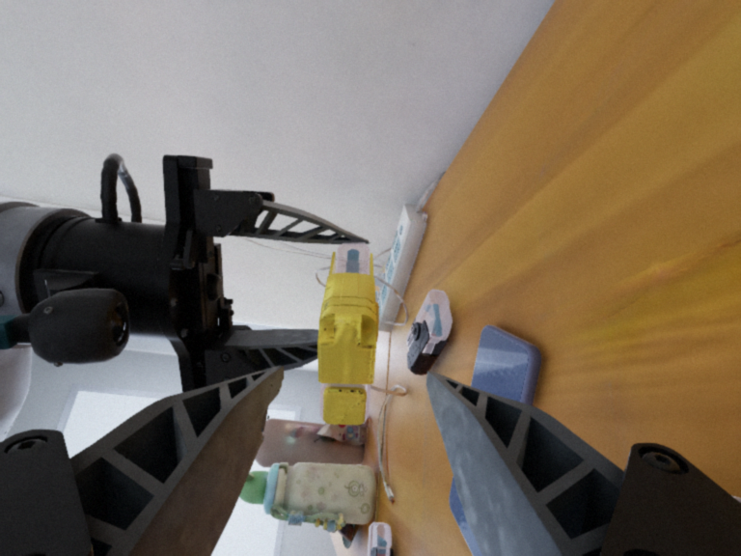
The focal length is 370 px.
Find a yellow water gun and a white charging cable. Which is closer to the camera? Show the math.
Yellow water gun: pixel (340, 307), depth: about 14.5 cm
White charging cable: pixel (378, 430), depth: about 57.9 cm
Compare the depths: 14.5 < 57.9
Answer: yellow water gun
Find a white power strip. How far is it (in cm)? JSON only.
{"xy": [411, 234], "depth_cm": 53.9}
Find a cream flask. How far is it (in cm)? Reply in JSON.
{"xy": [351, 491], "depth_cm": 55.8}
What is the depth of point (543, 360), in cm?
23.3
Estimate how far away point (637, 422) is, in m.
0.163
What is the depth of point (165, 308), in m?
0.181
